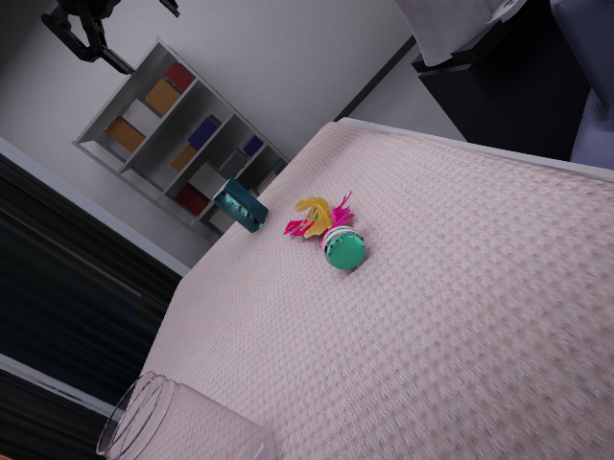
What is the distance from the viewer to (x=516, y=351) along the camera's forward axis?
173 mm

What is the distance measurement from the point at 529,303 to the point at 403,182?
21.0cm

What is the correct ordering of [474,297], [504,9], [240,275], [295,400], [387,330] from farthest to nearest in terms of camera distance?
[240,275] → [504,9] → [295,400] → [387,330] → [474,297]

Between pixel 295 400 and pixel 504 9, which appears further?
pixel 504 9

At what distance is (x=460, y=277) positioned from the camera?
231 millimetres

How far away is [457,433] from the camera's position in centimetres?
16.9

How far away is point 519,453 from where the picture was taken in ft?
0.478

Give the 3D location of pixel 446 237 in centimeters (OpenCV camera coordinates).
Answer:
(10.9, 0.6, 26.6)

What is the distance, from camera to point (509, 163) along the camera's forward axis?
0.880ft

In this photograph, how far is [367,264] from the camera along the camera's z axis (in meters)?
0.321

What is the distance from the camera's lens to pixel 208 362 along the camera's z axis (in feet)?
1.467

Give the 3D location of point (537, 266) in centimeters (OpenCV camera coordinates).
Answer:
(13.2, 2.1, 19.4)

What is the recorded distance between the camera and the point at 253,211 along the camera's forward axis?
680 millimetres

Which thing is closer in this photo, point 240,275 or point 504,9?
point 504,9

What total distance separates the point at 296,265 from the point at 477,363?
0.277 metres

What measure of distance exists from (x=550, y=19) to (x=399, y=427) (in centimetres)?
53.0

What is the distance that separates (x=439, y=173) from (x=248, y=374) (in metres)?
0.279

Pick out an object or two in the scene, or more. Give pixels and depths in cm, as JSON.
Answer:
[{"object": "teal case", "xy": [237, 206], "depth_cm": 66.2}, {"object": "colourful feather shuttlecock", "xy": [340, 242], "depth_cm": 31.8}]
